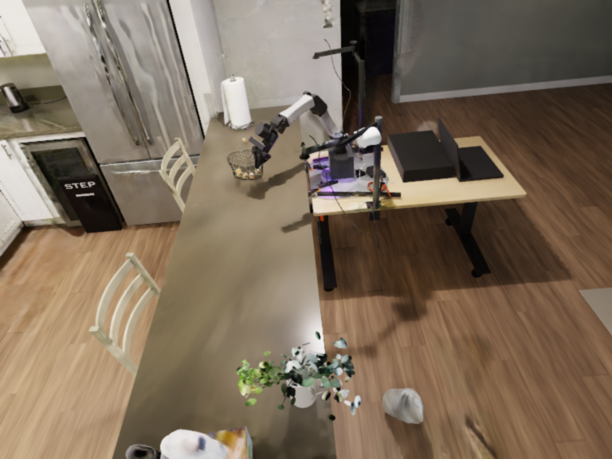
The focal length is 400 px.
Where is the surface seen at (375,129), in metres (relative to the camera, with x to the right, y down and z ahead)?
(0.325, -0.467, 1.877)

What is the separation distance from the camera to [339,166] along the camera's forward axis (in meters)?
2.374

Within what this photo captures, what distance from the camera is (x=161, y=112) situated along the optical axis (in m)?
2.805

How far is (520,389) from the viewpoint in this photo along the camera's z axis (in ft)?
7.023

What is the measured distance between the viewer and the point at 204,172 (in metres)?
2.342

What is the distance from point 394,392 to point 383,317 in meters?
0.669

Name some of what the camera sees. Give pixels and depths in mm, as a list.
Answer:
- bag (408, 412): 1758 mm
- laptop (472, 164): 2464 mm
- wooden chair (132, 261): 1795 mm
- potted plant (347, 365): 1093 mm

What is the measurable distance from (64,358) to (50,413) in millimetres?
356

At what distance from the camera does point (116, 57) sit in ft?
8.139

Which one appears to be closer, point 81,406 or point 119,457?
point 119,457

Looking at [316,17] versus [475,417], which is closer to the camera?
[475,417]

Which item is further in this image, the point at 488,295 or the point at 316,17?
the point at 316,17

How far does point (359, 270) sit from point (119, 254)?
1.930 m

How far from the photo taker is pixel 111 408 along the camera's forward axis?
2.247m

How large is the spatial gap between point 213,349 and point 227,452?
41.3 cm

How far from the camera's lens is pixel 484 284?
8.880 ft

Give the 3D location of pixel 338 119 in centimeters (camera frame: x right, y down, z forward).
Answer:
(29.5, -101.0, 368.2)

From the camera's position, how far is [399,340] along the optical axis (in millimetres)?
2427
